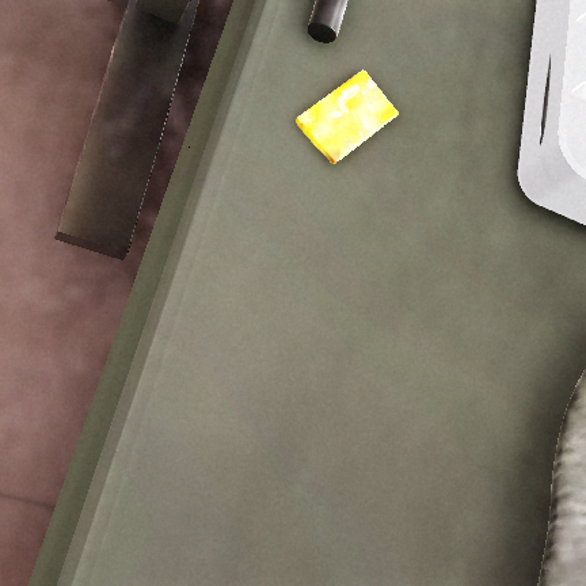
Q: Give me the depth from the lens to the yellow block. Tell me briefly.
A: Maybe 88.4 centimetres.
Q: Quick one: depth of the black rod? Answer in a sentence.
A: It's about 88.6 centimetres away.
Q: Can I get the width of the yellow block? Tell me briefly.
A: 4.5 centimetres, roughly.
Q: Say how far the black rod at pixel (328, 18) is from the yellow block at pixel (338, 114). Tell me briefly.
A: ~7.7 centimetres
